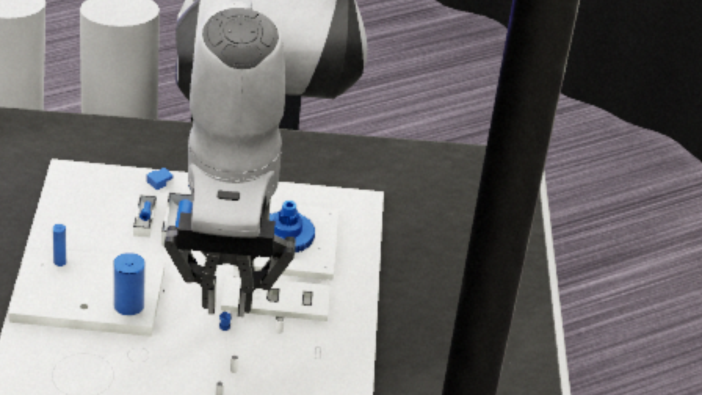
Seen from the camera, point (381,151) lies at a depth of 2.05 m.
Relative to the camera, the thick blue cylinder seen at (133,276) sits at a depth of 1.74 m.
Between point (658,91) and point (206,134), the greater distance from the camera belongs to point (658,91).
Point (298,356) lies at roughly 1.77 m from the camera.
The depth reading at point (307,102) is 3.36 m.
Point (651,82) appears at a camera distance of 3.31 m.
